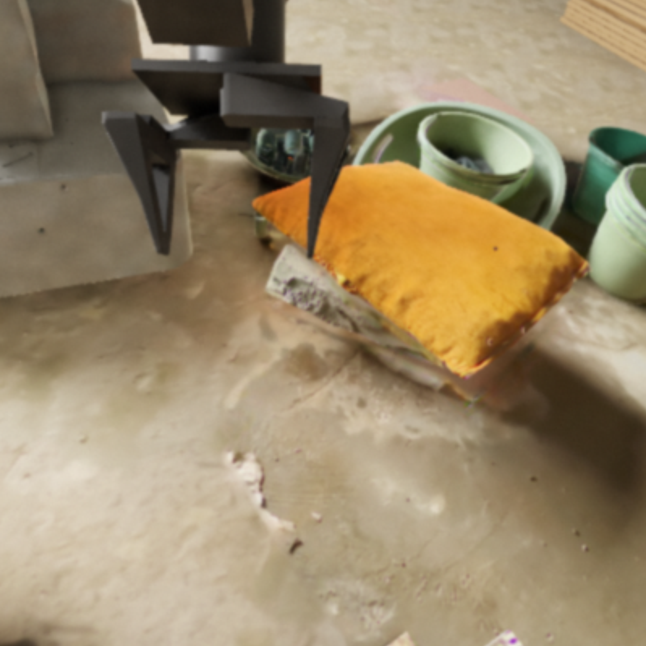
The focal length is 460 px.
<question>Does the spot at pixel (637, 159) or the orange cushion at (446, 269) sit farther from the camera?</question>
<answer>spot at pixel (637, 159)</answer>
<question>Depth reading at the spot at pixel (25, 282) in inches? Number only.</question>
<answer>27.8</answer>
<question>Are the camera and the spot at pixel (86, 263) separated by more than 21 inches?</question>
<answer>yes</answer>
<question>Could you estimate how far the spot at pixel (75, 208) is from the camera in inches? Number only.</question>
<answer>25.6</answer>
